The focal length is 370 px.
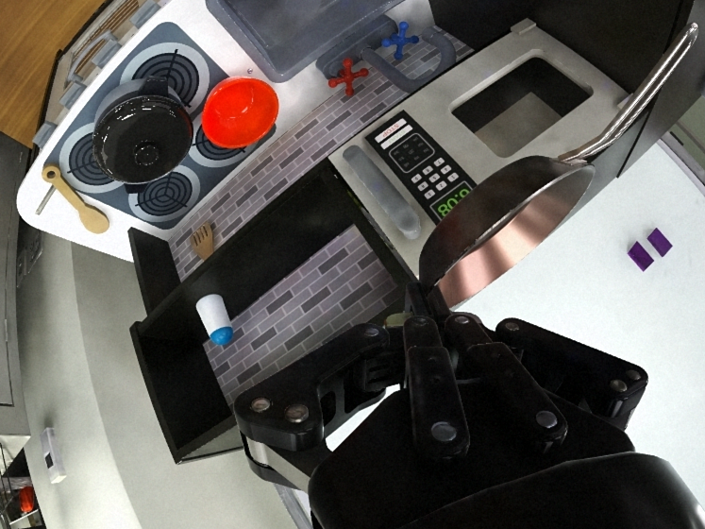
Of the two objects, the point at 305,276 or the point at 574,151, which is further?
the point at 305,276

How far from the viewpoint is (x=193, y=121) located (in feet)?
1.45

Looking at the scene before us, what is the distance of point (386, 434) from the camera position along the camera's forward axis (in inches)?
3.15

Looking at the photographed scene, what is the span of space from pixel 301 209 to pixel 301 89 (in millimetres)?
232

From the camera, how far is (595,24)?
229 mm

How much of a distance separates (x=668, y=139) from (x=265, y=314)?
2.519ft

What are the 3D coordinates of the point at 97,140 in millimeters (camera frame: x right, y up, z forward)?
(-272, 133, 311)

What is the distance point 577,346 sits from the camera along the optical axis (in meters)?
0.11

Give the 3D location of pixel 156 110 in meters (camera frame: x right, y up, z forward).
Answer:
(-0.205, 0.161, 0.324)

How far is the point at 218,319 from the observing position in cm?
39.9

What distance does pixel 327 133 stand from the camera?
519 millimetres

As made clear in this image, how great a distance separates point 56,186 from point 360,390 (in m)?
0.49

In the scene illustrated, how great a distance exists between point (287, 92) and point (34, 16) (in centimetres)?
68.4

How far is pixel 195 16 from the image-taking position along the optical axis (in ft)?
1.07

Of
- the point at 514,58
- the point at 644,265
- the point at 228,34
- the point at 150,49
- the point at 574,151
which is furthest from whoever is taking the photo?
the point at 644,265

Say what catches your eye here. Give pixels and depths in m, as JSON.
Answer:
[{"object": "black pot lid", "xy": [125, 154], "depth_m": 0.340}, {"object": "pan", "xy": [477, 247], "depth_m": 0.229}, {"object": "wooden spatula", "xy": [207, 247], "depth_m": 0.537}, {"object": "orange red bowl", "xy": [255, 107], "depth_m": 0.467}]

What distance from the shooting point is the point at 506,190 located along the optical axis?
135 millimetres

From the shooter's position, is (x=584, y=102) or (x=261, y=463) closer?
(x=261, y=463)
